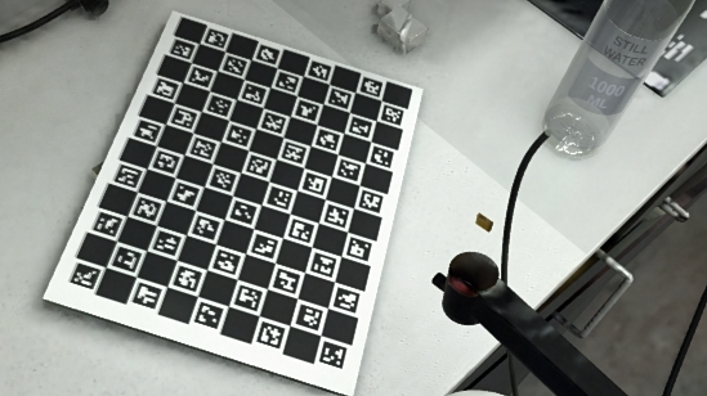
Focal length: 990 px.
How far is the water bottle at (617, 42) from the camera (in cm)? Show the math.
True span ≈ 7.1 cm
Edge pixels: (589, 26), (654, 65)
Span in the image = √((654 − 589)² + (65 − 26)²) = 76 px
Distance = focal length × true span ÷ span in the image = 990 × 7.1 ÷ 76 = 92.5 cm
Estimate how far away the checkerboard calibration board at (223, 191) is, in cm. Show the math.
True span ≈ 29.2 cm
Edge pixels: (108, 155), (387, 244)
Span in the image = √((387 − 108)² + (244 − 155)²) = 293 px
Distance = focal length × true span ÷ span in the image = 990 × 29.2 ÷ 293 = 98.7 cm
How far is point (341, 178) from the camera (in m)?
1.014
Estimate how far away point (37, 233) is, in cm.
95.6
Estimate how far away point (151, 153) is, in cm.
99.3
